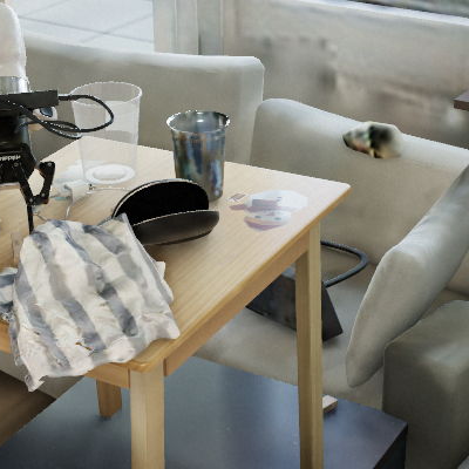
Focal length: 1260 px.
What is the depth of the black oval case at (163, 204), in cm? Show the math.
True size ~ 9.3 cm
Edges: (158, 180), (171, 244)
Size in pixels = sqrt((171 - 158)**2 + (244 - 180)**2) = 65 px
Distance = focal length * true size / size in pixels = 1260 * 9.3 / 65 = 180.3 cm
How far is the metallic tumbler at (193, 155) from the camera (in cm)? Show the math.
True size ~ 7.8 cm
Edges: (173, 153), (224, 158)
Size in pixels = sqrt((224 - 173)**2 + (158 - 153)**2) = 51 px
Distance = focal length * true size / size in pixels = 1260 * 7.8 / 51 = 192.7 cm
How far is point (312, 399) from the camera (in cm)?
207.2
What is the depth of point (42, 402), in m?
3.174
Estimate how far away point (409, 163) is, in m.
2.894
